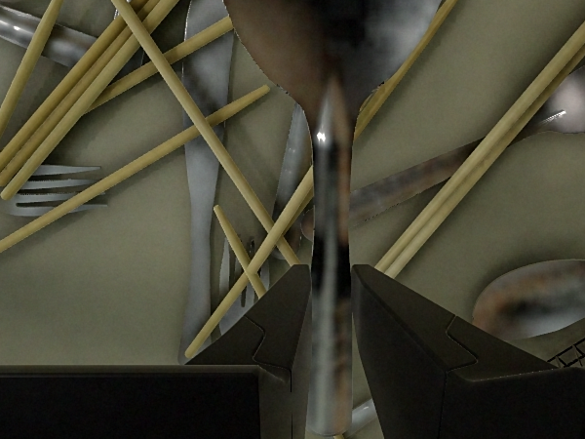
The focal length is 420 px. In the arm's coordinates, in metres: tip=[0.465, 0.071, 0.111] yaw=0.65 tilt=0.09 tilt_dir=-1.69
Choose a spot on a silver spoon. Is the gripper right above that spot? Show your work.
Silver spoon: at (516, 315)
Spot straight below the gripper: (321, 182)
Offset right in the picture ≈ 0.095 m
Offset up in the picture ≈ -0.071 m
Picture right, in the arm's axes = (cos(yaw), sin(yaw)) = (cos(0.65), sin(0.65)) = (0.796, 0.605)
Picture up, in the arm's axes = (-sin(yaw), cos(yaw)) = (-0.605, 0.796)
Move = offset right × picture right + offset up × picture up = 0.095 × (0.796, 0.605) + (-0.071) × (-0.605, 0.796) = (0.119, 0.001) m
Goal = tip + move = (0.465, 0.071) + (0.119, 0.001) = (0.584, 0.072) m
Length of the move = √(0.119² + 0.001²) = 0.119 m
Lined up (within 0.02 m)? 0.119 ≥ 0.02, so no
